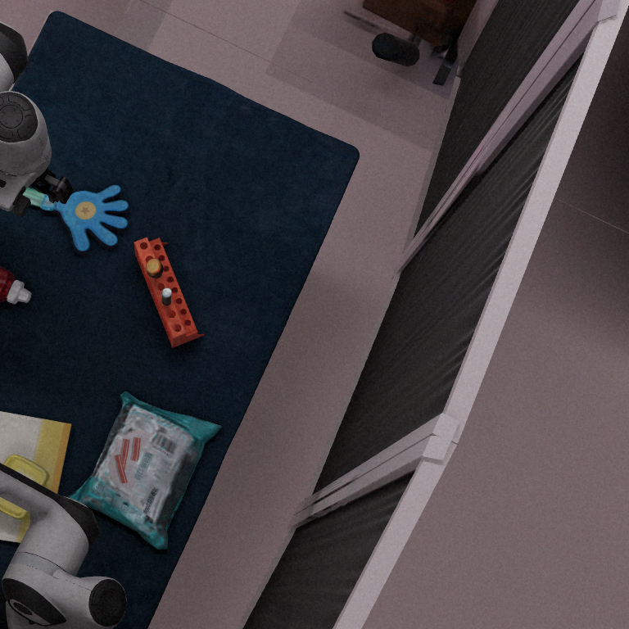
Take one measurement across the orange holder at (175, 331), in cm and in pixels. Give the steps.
Real size ≈ 19.2 cm
Opposite edges: (146, 237), (188, 341)
Size in pixels = √((188 − 146)² + (341 − 237)²) = 112 px
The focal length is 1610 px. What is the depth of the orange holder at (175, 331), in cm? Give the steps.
Depth = focal length × real size ÷ size in pixels = 1610 × 19.2 ÷ 112 = 276.0 cm
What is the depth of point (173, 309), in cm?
267.4
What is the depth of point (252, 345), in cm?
278.5
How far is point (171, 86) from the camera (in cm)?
284.7
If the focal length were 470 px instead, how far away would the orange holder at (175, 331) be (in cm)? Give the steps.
Depth = focal length × real size ÷ size in pixels = 470 × 19.2 ÷ 112 = 80.6 cm
